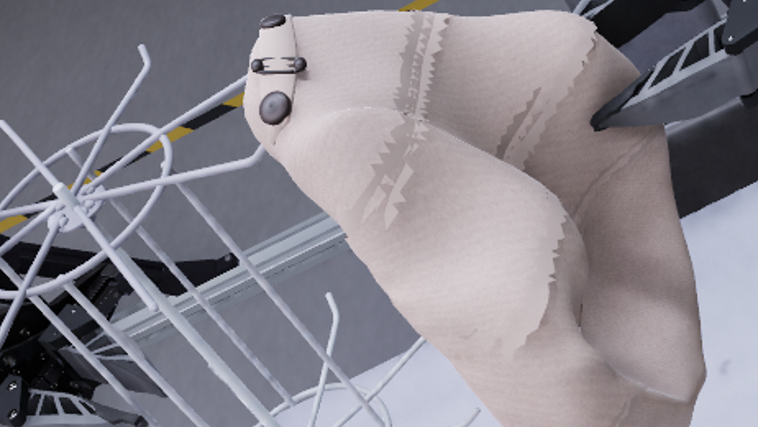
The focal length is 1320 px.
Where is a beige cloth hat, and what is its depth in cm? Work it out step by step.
Location: (614, 342)
Edges: (371, 11), (694, 405)
Apparent size = √((694 − 371)² + (405 − 11)²) = 509 px
Real size ≈ 21.0 cm
Depth = focal length × real size ÷ apparent size = 1320 × 21.0 ÷ 509 = 54.5 cm
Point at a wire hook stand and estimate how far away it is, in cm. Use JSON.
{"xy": [64, 214], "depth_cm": 57.9}
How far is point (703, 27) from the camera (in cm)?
102.3
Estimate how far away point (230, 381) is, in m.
0.65
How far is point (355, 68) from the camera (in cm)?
50.6
